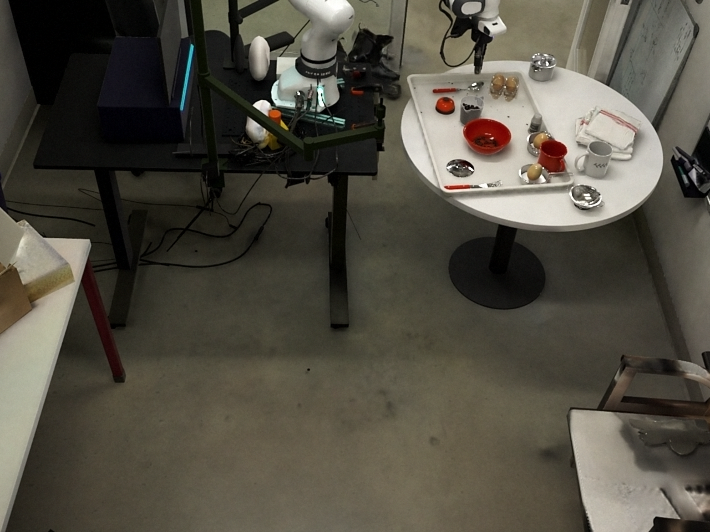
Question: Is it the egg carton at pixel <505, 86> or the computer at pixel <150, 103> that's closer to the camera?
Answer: the computer

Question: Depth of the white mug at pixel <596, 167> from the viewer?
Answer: 2.76 m

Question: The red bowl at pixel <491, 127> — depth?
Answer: 2.90 m

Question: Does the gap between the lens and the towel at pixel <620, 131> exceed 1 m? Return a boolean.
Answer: true

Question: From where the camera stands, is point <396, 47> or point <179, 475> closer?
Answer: point <179, 475>

